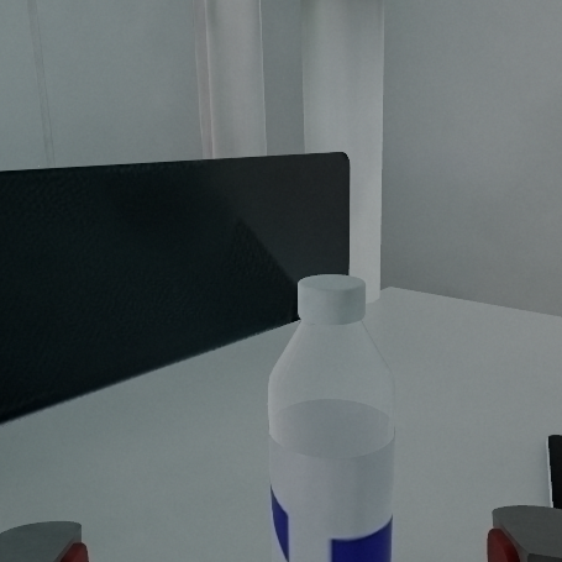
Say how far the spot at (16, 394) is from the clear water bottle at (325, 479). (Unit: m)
0.432
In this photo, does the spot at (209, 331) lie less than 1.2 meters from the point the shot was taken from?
Yes.
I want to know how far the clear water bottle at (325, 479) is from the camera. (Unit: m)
0.264
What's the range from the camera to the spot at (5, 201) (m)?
0.558
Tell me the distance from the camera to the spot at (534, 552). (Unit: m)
0.120
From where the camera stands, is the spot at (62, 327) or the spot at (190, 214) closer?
spot at (62, 327)
